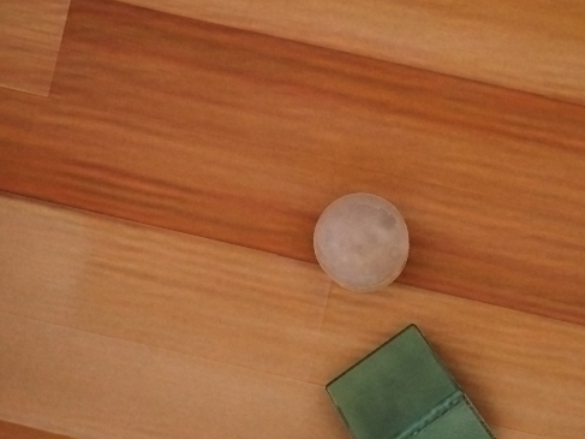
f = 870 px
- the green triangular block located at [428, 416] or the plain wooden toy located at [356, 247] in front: the plain wooden toy
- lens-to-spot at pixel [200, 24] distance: 24 centimetres
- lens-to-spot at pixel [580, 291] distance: 23 centimetres
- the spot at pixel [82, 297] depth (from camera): 24 centimetres
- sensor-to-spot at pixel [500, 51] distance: 24 centimetres
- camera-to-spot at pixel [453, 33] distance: 24 centimetres
